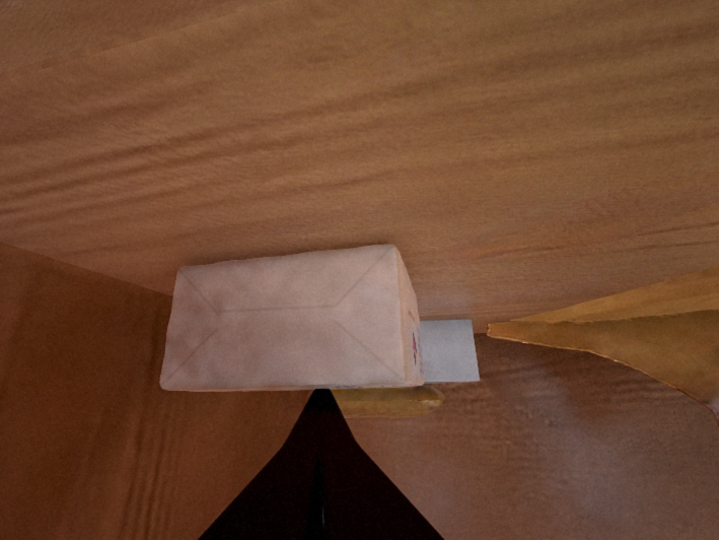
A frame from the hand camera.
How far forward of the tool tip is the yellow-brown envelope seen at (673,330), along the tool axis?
60 mm in the pointing direction.
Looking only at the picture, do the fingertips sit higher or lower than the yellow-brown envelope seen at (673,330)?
The fingertips are lower in the picture.
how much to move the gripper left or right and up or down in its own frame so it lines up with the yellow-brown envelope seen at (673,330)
Go 176 mm to the right and 19 mm down.
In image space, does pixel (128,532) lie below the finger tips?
Yep.
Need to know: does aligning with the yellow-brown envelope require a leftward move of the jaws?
nope
